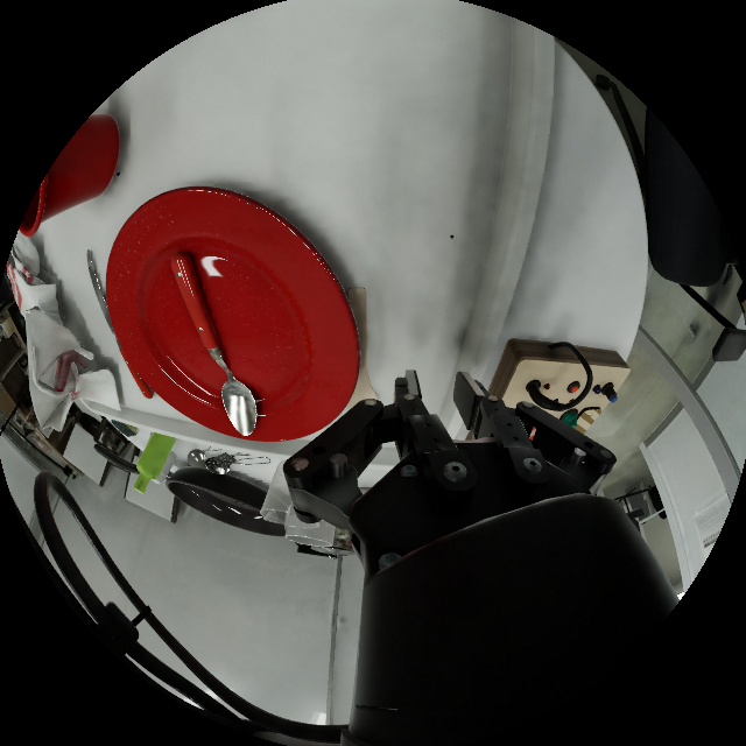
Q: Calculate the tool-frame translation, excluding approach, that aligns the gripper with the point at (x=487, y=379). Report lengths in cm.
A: 6.5 centimeters to the right, 2.2 centimeters down.
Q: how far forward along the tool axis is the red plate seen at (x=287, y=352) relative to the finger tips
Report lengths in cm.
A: 4.4 centimeters.
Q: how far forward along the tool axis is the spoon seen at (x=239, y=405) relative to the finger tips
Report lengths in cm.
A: 6.0 centimeters.
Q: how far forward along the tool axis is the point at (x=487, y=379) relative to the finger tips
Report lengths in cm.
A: 6.1 centimeters.
